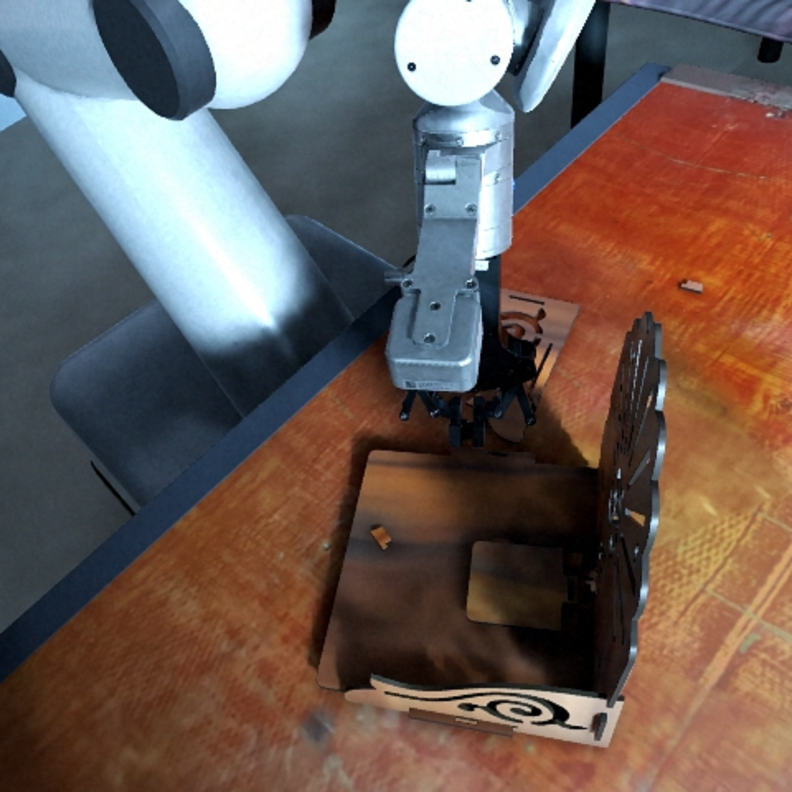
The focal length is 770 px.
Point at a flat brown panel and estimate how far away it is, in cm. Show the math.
Position in the image: (527, 570)
Opposite edges: (468, 581), (577, 592)
Size in the image = sqrt((577 - 468)^2 + (592 - 581)^2) = 110 px
Real size: about 6.8 cm
Distance from the camera = focal length * real size / size in the image = 770 * 6.8 / 110 = 47.6 cm
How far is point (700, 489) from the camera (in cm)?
54.2
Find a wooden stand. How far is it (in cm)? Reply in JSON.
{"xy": [423, 641], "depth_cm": 49.7}
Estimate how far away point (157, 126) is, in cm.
77.9
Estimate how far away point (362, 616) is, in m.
0.515
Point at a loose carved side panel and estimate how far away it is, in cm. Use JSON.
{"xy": [556, 335], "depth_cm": 65.0}
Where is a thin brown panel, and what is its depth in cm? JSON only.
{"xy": [576, 566], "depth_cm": 50.1}
